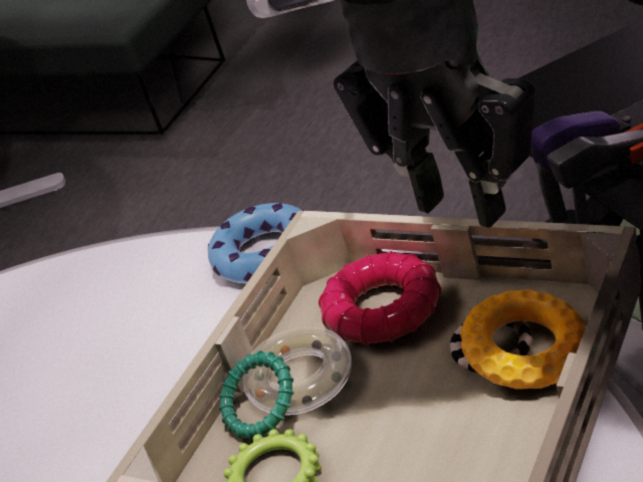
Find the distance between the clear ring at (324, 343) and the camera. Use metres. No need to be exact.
0.84m.
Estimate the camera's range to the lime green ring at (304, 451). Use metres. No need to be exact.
0.77m.
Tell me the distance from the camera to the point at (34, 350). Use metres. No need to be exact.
0.97m.
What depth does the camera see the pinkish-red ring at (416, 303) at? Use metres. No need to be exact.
0.84m.
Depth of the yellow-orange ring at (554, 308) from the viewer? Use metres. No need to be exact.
0.79m.
